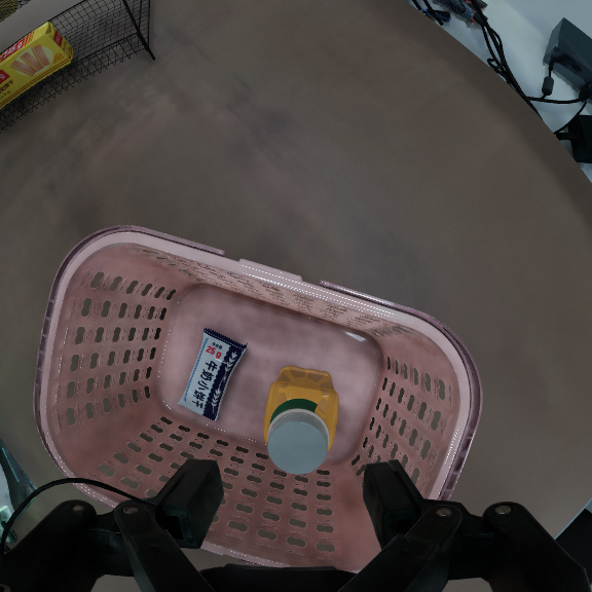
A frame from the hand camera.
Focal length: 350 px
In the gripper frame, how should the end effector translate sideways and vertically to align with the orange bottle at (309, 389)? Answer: right 0.9cm, up 2.4cm
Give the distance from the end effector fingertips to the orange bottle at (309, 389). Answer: ~10.4cm
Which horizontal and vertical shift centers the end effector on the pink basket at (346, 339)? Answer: right 4.7cm, up 5.6cm
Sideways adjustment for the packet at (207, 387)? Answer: left 9.7cm
